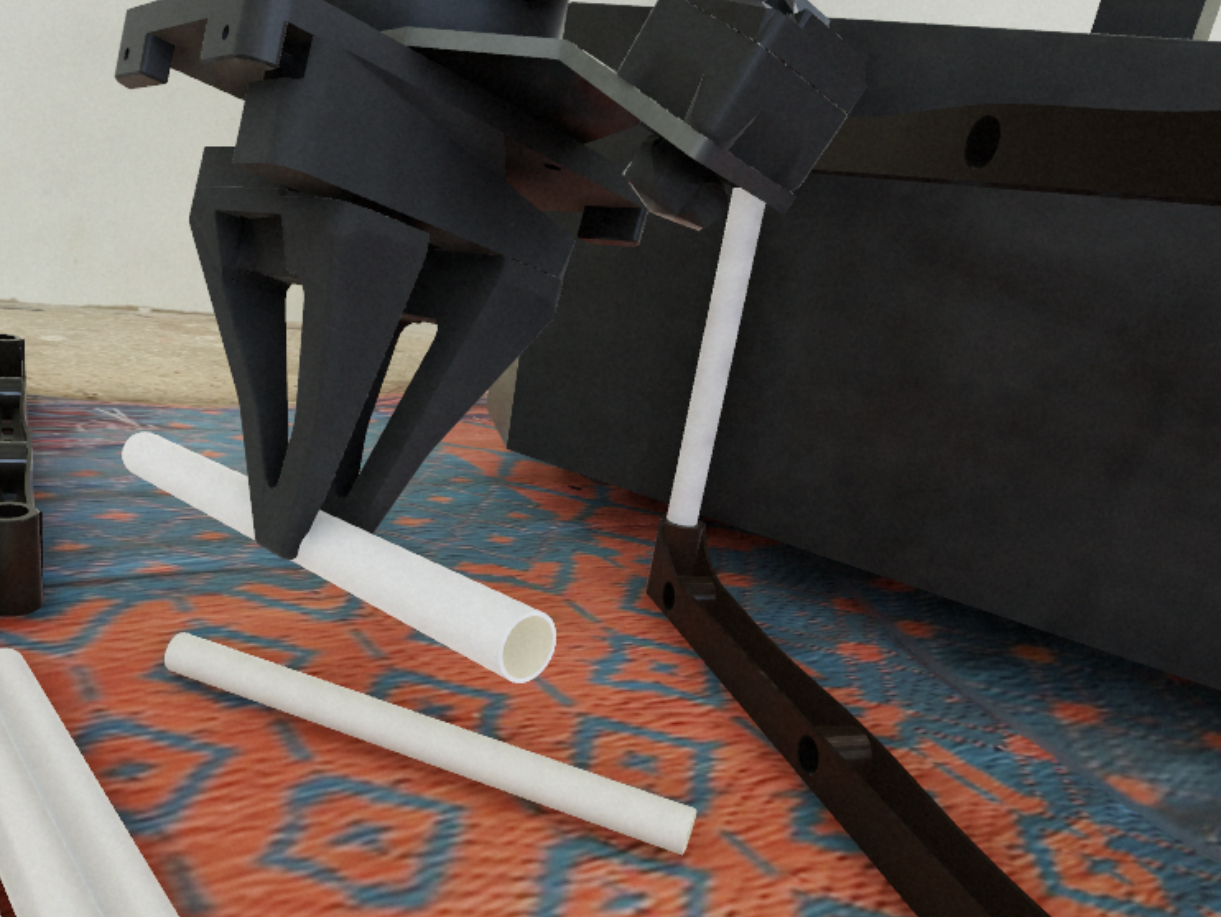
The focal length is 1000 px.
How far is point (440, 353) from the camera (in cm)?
21.5
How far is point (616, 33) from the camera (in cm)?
44.0
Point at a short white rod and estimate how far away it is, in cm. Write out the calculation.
Position in the image: (481, 618)
Edge pixels: (412, 627), (442, 566)
Apparent size = √((442 - 412)² + (627 - 566)²) = 68 px
Real size ≈ 1.3 cm
Depth = focal length · real size / apparent size = 1000 · 1.3 / 68 = 19.1 cm
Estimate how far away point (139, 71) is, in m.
0.194
